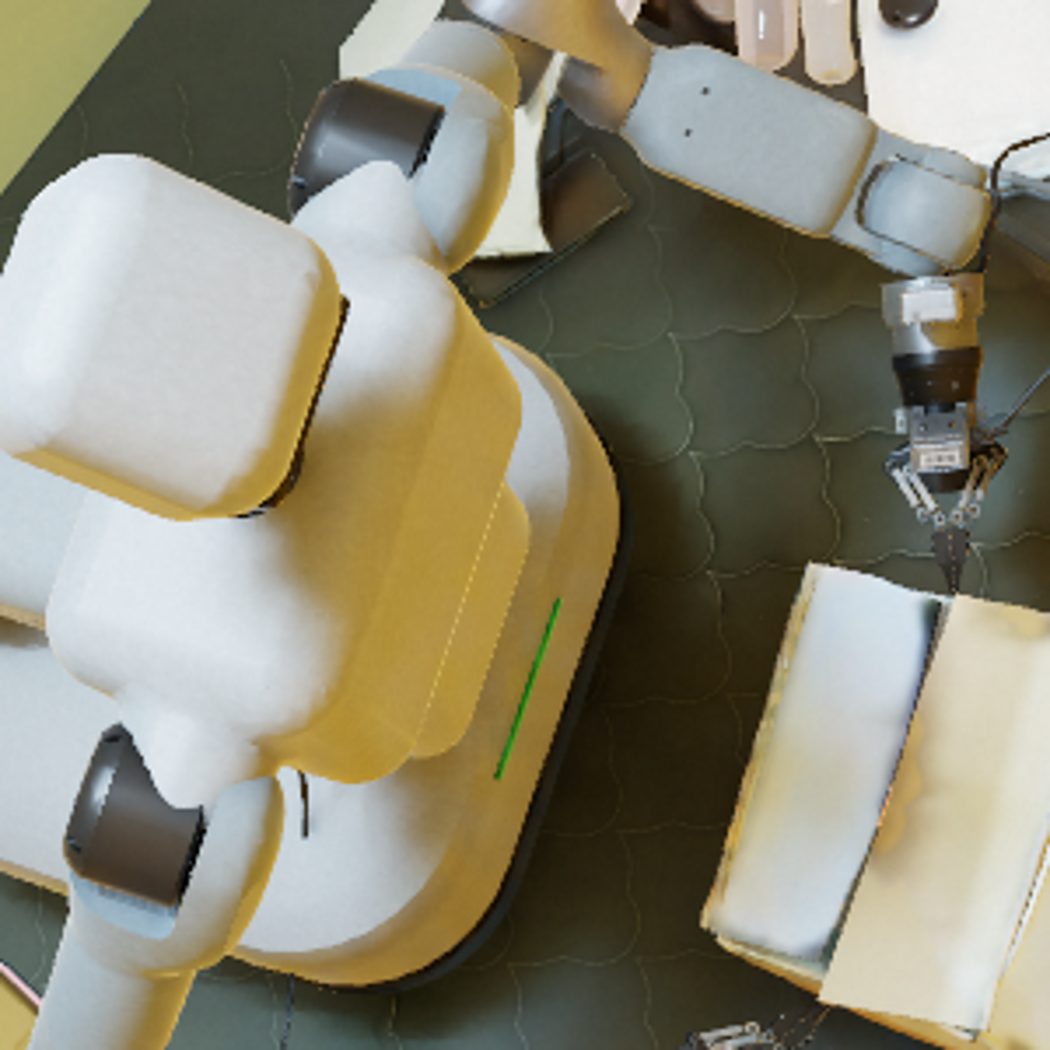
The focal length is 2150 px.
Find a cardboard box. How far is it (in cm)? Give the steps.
Position in the image: (918, 691)
Edges: (886, 1024), (1009, 605)
Size in pixels = √((1009 - 886)² + (1024 - 605)²) = 437 px
Real size ≈ 32.6 cm
Depth = focal length × real size / size in pixels = 2150 × 32.6 / 437 = 160.4 cm
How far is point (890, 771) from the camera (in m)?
1.637
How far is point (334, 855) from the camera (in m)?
1.748
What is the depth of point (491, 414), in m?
1.345
